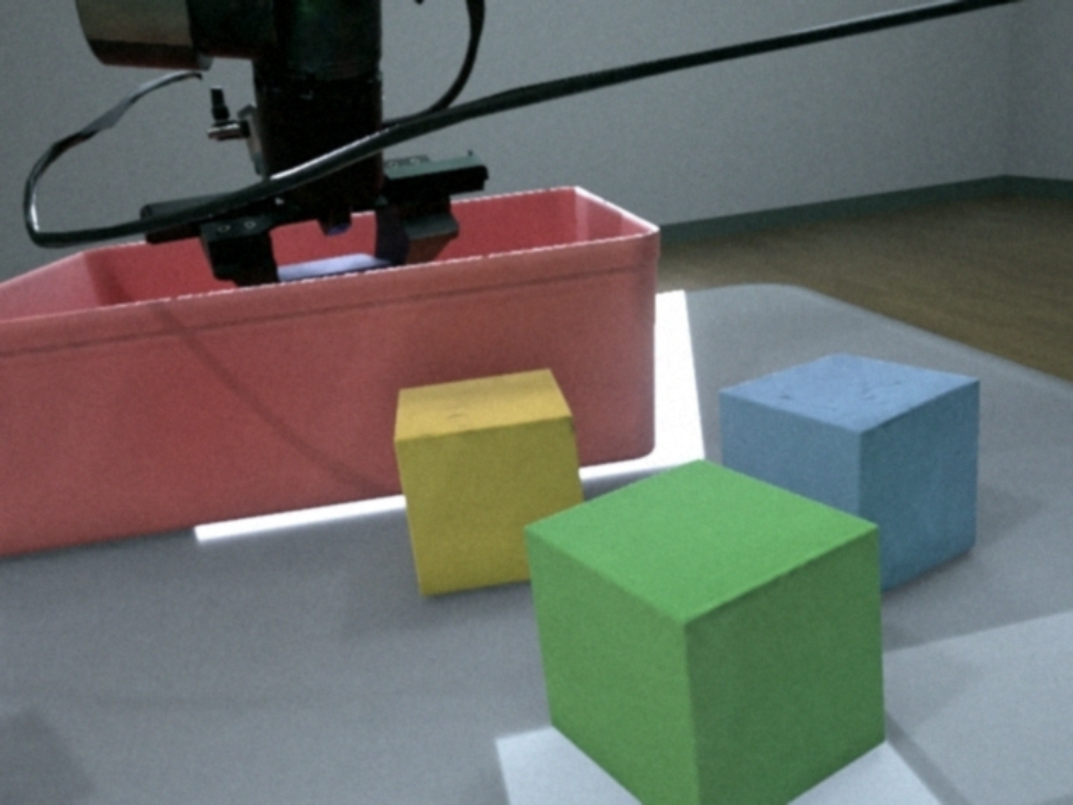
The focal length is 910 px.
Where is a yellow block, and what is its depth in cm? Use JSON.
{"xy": [496, 464], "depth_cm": 30.6}
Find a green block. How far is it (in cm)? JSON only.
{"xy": [678, 612], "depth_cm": 18.2}
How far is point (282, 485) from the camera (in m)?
0.40
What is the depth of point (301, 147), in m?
0.40
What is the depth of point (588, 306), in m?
0.38
